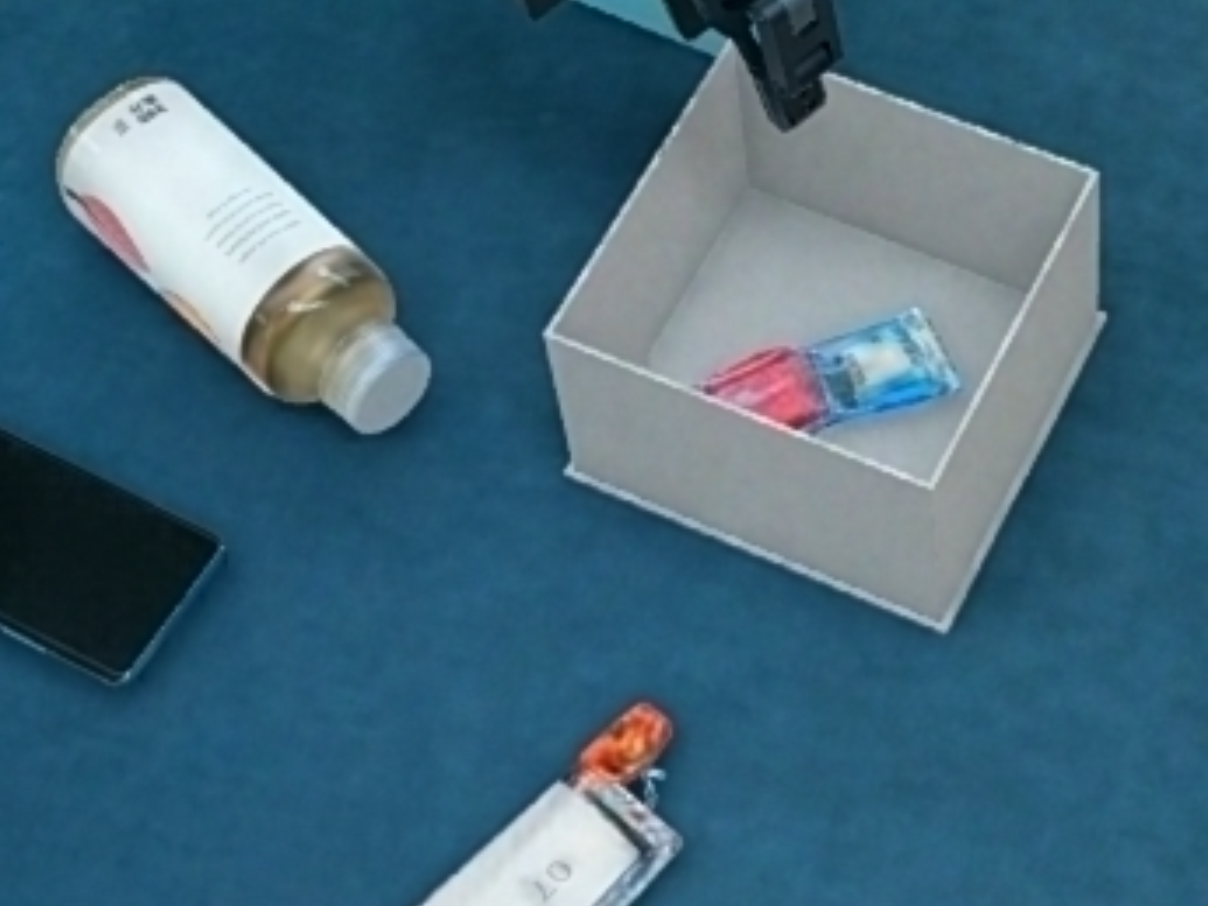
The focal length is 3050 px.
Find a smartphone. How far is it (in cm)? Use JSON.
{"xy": [141, 561], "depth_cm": 117.9}
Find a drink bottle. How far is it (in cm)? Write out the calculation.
Position in the image: (232, 257)
Edges: (164, 296), (276, 174)
Apparent size = sqrt((276 - 164)**2 + (296 - 174)**2) = 166 px
Physical size ~ 6.6 cm
Distance from the camera = focal length * physical size / apparent size = 3050 * 6.6 / 166 = 121.3 cm
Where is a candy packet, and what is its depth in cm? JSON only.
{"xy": [919, 369], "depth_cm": 121.0}
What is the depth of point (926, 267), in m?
1.250
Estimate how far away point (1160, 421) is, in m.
1.213
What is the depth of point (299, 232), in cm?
119.2
